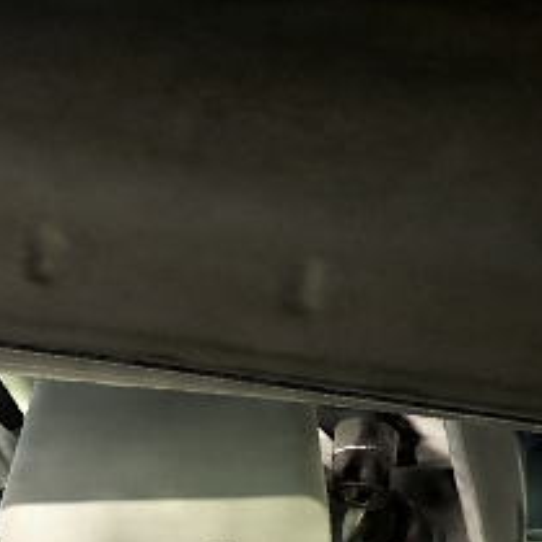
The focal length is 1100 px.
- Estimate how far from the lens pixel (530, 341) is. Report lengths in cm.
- approx. 9.6 cm
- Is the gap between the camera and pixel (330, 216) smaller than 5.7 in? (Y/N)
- Y
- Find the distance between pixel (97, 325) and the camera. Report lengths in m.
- approx. 0.099 m
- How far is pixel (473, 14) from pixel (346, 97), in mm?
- approx. 15 mm
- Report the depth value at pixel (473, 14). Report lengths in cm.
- approx. 9.5 cm
